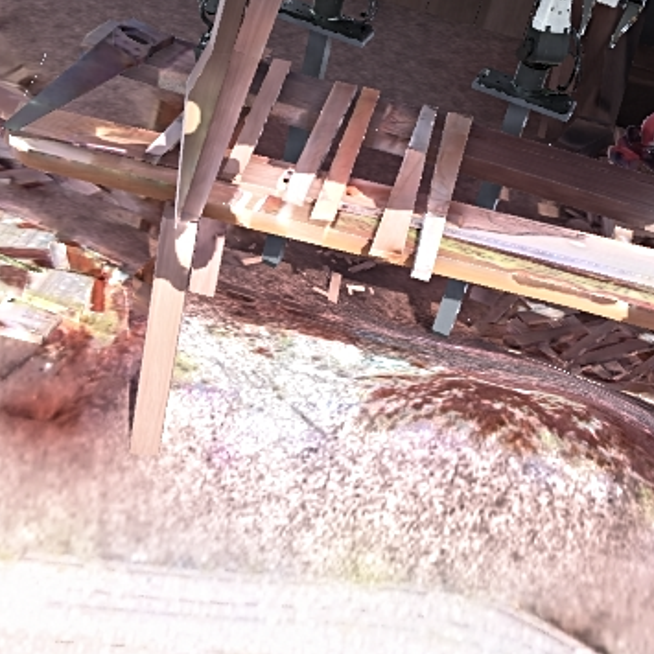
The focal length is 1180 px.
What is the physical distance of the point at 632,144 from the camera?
3.412 metres

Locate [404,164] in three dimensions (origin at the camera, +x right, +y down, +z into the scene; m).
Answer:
(0.145, -0.305, 2.232)

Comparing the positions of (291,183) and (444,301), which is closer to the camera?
(291,183)

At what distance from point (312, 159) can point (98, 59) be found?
503 mm

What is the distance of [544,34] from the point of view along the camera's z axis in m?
2.358

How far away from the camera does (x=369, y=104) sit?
2391 mm

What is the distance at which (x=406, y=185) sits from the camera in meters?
2.176

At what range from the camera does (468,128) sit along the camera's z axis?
7.847 ft

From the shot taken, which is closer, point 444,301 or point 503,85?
point 503,85

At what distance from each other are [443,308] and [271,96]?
2.438 ft

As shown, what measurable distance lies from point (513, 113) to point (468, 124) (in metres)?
0.147

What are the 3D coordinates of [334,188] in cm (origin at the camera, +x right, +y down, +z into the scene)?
(1.3, -24.7, 212.0)

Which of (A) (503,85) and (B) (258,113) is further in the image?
(A) (503,85)

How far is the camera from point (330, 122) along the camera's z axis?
230.6 centimetres

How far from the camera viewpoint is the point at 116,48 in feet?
7.816

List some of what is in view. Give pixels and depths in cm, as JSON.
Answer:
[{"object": "hand saw", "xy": [81, 72], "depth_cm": 228.8}, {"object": "wooden slat", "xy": [260, 116], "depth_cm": 227.3}]

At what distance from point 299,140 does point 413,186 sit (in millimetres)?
616

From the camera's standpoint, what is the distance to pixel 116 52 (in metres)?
2.372
